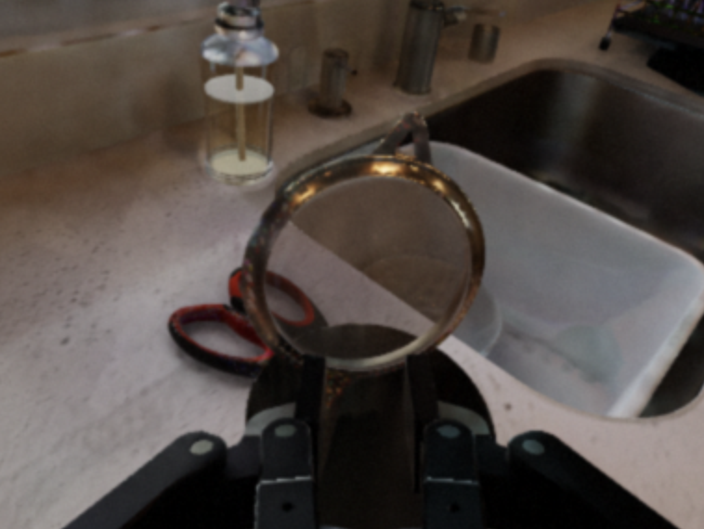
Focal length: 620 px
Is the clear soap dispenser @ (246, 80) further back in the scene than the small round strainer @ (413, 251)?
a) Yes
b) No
a

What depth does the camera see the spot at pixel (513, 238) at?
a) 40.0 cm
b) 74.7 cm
b

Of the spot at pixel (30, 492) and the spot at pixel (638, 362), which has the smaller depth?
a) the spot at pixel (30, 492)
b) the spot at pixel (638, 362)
a

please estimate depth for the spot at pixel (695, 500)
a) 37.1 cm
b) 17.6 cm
a

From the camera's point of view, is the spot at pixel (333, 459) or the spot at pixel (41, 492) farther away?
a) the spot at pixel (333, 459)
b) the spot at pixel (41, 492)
b

